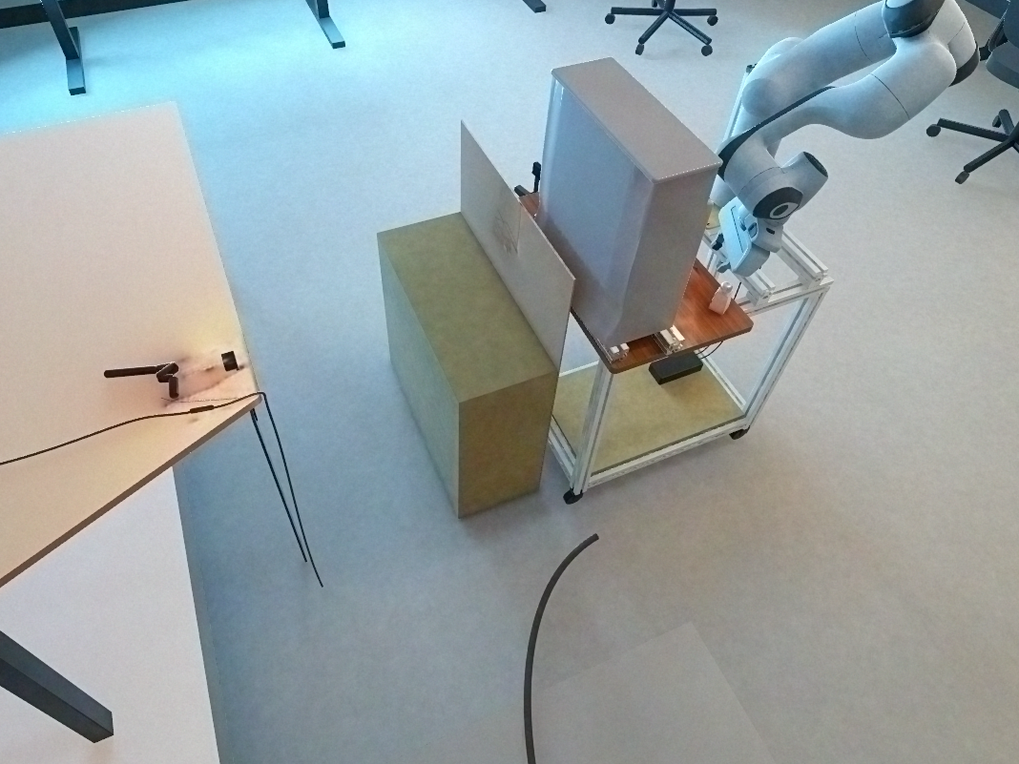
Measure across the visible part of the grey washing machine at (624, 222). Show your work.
Actual span ≈ 52.7 cm
Edges: (611, 347), (640, 83)
Span in pixels = √((640 - 611)² + (347 - 83)²) = 266 px
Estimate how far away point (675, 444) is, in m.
2.148
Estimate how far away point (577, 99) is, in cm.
136.7
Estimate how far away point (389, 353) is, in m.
2.446
